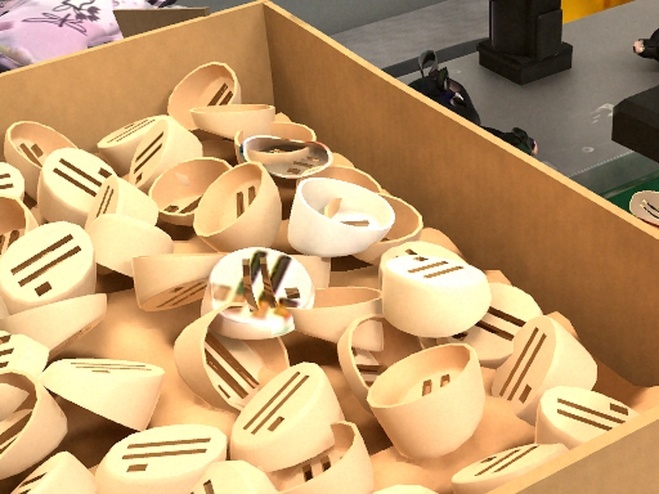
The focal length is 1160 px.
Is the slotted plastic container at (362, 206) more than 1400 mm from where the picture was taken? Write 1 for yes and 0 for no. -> 0
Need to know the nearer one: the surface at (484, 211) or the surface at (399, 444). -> the surface at (399, 444)
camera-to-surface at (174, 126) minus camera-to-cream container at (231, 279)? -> 152 mm
